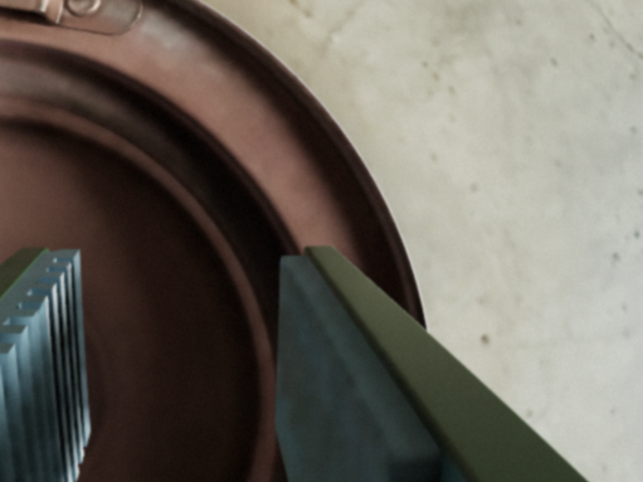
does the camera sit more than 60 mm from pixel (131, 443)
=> yep
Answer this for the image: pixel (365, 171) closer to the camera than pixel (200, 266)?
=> yep
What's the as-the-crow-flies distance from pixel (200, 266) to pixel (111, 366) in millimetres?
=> 33
